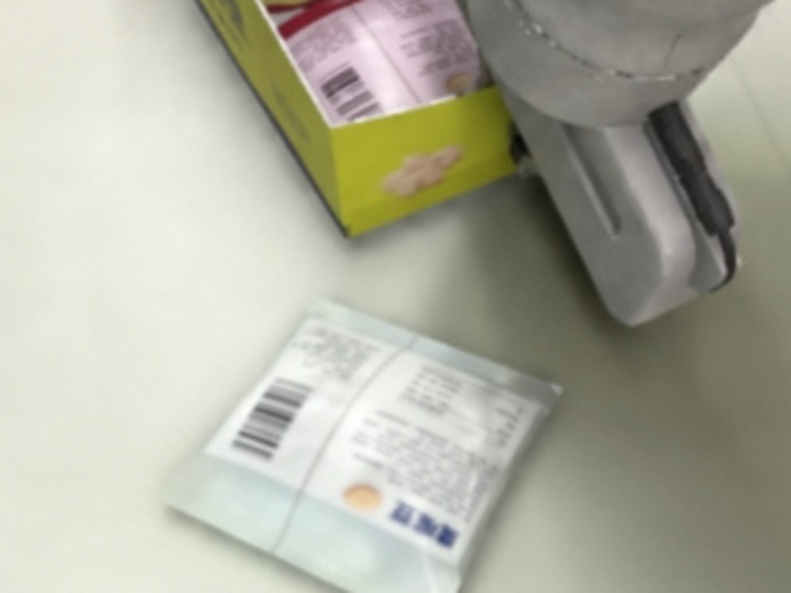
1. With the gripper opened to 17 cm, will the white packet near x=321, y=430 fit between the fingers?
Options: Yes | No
Yes
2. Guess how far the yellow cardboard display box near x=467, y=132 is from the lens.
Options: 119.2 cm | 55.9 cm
55.9 cm
